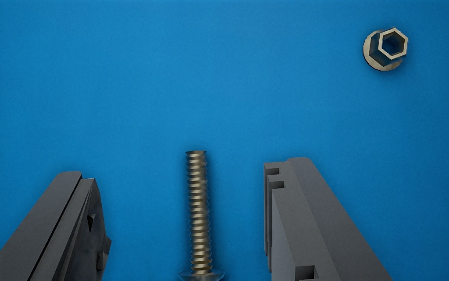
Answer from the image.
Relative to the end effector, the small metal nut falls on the right.
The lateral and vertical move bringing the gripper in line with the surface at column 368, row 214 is 4.0 centimeters to the right and 1.7 centimeters down.
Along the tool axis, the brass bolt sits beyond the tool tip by 2.4 centimeters.
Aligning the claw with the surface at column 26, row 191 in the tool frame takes 3.7 centimeters to the left and 1.1 centimeters down.
